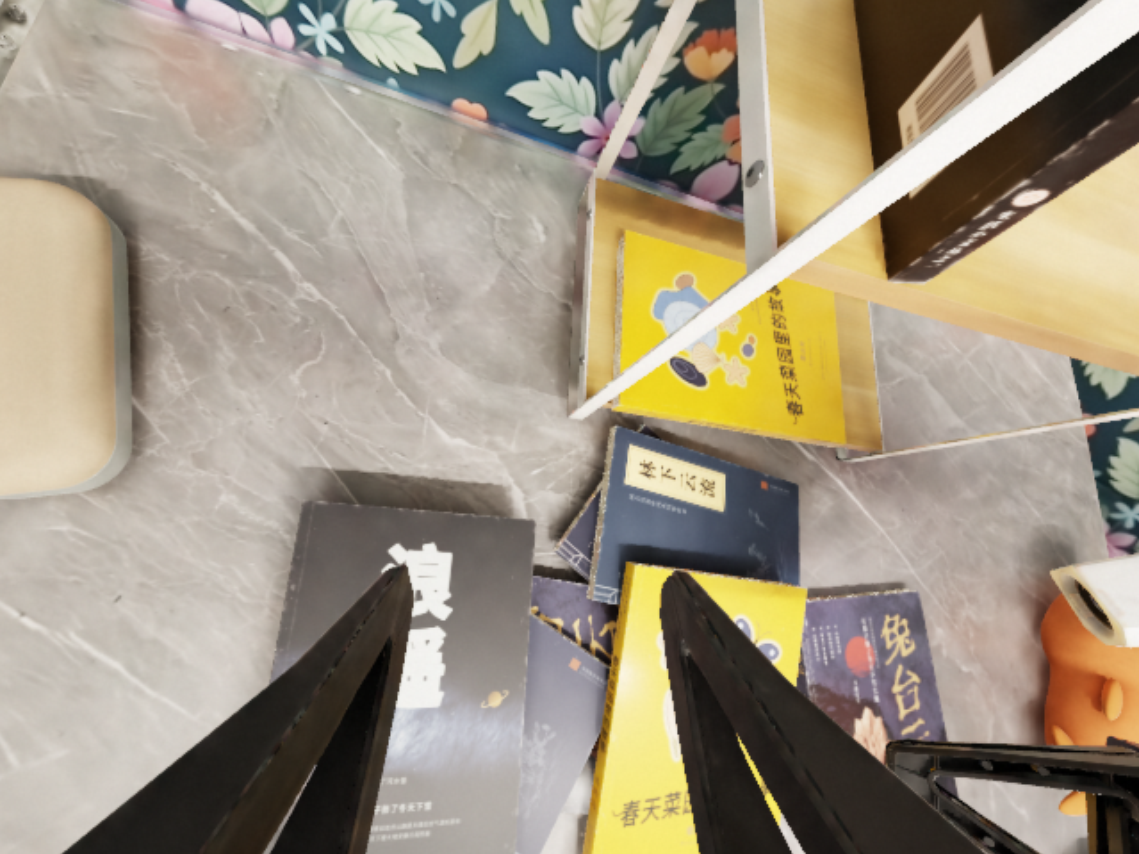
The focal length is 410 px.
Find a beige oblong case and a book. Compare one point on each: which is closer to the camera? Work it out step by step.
Beige oblong case: at (15, 396), depth ≈ 20.7 cm
Book: at (567, 548), depth ≈ 29.1 cm
Comparison: 20.7 < 29.1
Answer: beige oblong case
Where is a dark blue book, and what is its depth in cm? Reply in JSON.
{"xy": [655, 514], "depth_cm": 30.9}
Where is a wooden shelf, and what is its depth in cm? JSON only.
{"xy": [1070, 286], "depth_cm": 17.9}
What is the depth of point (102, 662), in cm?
23.3
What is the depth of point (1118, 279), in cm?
19.1
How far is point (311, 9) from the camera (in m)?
0.321
